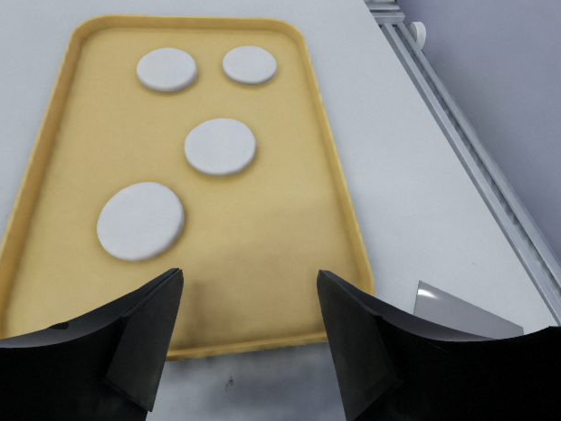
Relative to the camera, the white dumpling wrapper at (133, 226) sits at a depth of 16 centimeters.
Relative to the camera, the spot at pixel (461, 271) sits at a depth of 20 centimeters.
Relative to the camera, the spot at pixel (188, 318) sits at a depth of 15 centimeters.
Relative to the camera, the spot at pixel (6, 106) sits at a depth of 21 centimeters.
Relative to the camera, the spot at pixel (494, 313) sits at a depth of 19 centimeters.
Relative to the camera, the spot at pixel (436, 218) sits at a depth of 22 centimeters.
